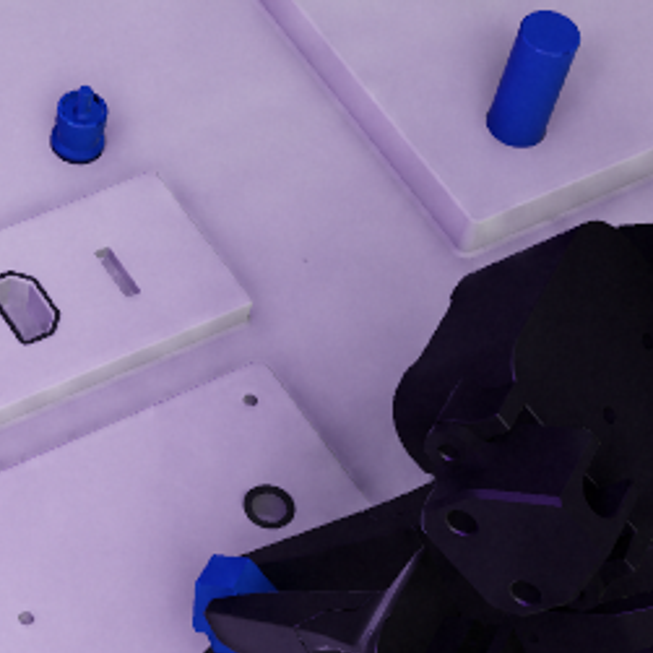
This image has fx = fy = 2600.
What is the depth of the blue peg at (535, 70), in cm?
70.1
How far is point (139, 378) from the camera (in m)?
0.664
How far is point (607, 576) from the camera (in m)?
0.462
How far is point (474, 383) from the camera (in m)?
0.456
